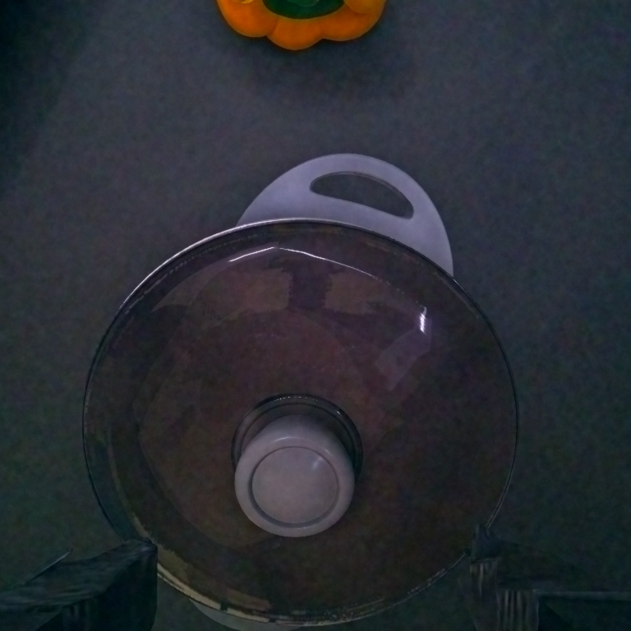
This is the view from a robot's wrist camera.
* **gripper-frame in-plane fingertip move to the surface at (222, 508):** 0.024 m left and 0.016 m down
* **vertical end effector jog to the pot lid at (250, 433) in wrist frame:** 0.005 m up
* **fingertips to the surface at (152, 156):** 0.143 m
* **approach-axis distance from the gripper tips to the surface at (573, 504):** 0.108 m
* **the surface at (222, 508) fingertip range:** 0.047 m
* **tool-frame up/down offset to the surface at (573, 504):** 0.061 m down
